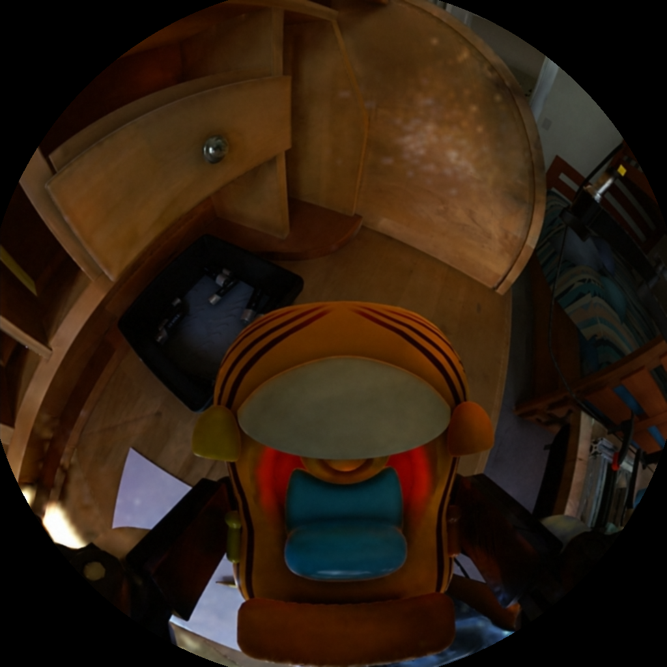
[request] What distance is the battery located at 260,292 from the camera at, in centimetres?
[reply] Maybe 27.6 centimetres.
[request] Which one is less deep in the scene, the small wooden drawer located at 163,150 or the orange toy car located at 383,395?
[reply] Closer: the orange toy car
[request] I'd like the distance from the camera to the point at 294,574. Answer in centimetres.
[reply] The depth is 3.5 centimetres.
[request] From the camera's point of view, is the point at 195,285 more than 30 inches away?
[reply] no
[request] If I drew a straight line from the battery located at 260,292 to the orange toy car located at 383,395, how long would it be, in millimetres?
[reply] The distance is about 259 millimetres.
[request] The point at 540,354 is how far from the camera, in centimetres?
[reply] It's about 104.1 centimetres away.
